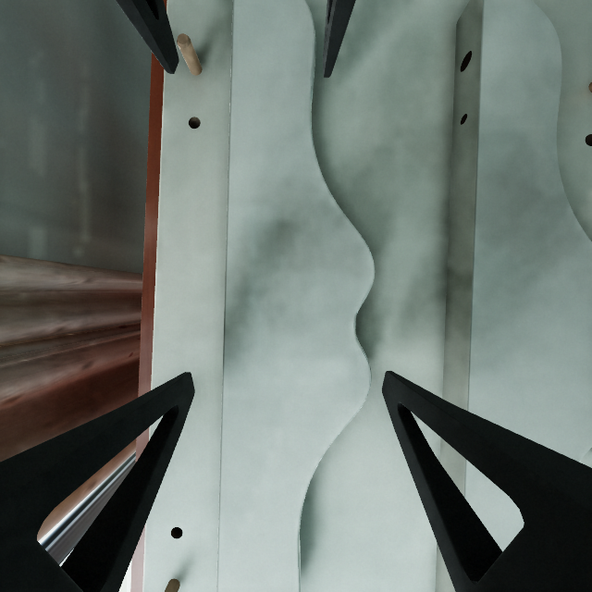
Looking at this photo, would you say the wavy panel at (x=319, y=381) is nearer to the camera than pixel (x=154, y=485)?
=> no
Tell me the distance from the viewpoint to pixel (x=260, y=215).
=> 0.107 metres
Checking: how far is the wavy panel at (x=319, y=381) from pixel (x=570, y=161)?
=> 0.208 metres
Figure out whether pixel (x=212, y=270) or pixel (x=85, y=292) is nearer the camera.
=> pixel (x=212, y=270)
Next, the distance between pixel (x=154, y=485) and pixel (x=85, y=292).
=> 0.438 metres
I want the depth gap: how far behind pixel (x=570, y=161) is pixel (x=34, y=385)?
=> 0.131 metres
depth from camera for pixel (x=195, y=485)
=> 0.125 metres
